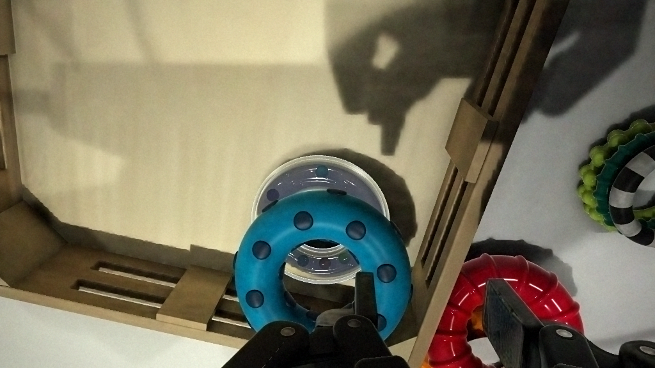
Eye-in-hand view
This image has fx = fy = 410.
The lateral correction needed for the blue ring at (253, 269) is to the left.
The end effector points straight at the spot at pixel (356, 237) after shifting 0.03 m left and 0.01 m up.
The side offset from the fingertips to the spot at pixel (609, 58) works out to 0.10 m right.
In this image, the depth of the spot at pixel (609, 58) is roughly 0.21 m.
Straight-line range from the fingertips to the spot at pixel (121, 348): 0.27 m.
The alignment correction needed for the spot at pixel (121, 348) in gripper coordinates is 0.21 m left and 0.12 m down.
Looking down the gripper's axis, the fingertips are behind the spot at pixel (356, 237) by 0.04 m.
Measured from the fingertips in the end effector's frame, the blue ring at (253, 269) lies 0.08 m left, 0.01 m down and 0.04 m forward.
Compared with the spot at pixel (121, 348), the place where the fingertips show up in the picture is higher.
